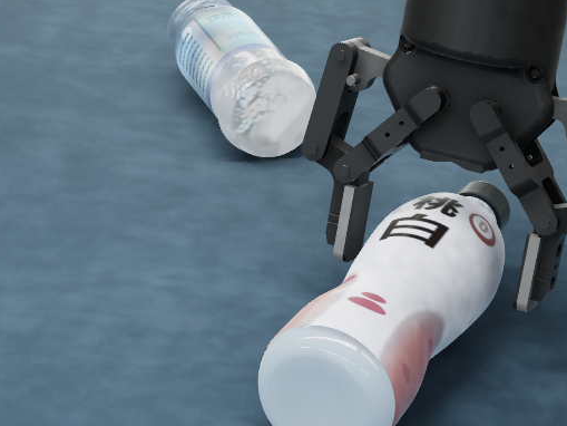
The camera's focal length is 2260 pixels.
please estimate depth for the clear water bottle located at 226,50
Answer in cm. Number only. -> 125.3
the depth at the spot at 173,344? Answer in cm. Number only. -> 106.4
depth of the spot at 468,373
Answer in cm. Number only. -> 105.9
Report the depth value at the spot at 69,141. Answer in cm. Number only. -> 124.9
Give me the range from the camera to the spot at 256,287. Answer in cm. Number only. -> 111.8
